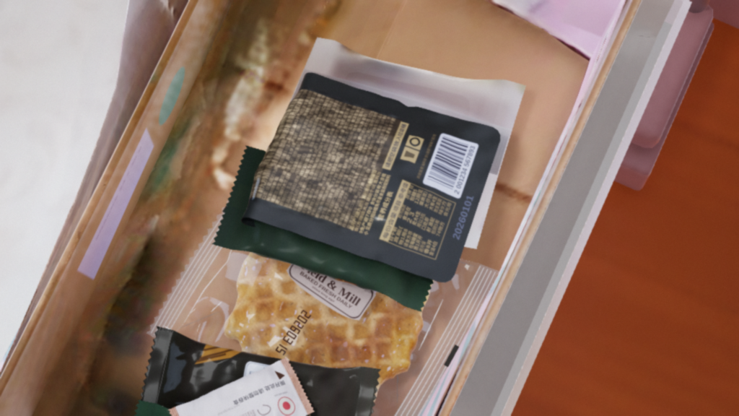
<question>Report the point-to-point distance between the spot at pixel <102, 174> and the spot at pixel <441, 393>. (in m) Digits only.</question>
<answer>0.18</answer>
<question>Range to the spot at pixel <306, 81> (m)? Digits only.</question>
<answer>1.23</answer>
<question>I want to know how far the spot at pixel <159, 240> is from the camera. (in m) Digits only.</question>
<answer>1.24</answer>
